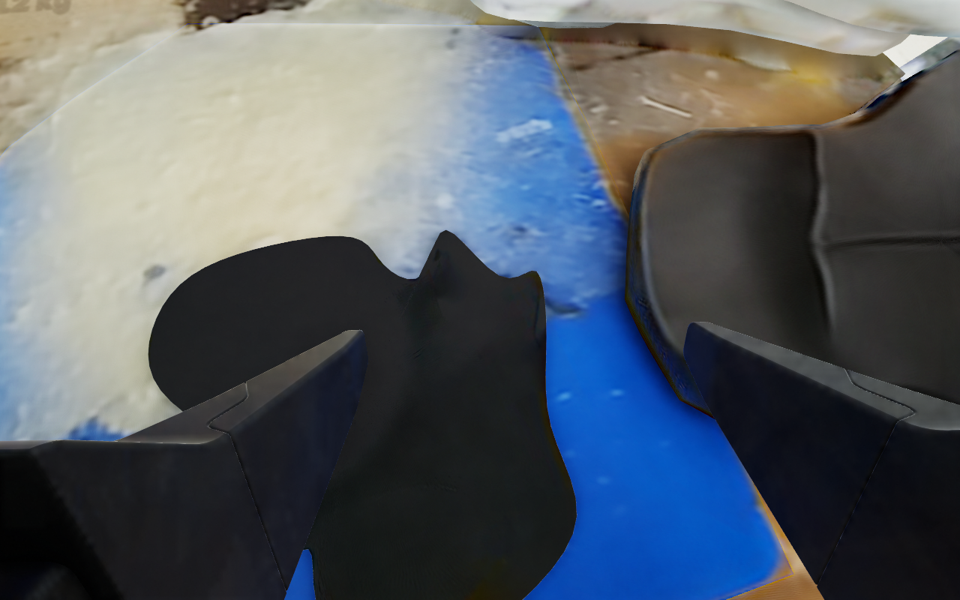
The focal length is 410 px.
Point (491,328) sits six centimetres from the gripper's fingertips.
Point (470,130) sits thirteen centimetres from the gripper's fingertips.
Point (466,25) sits twenty centimetres from the gripper's fingertips.
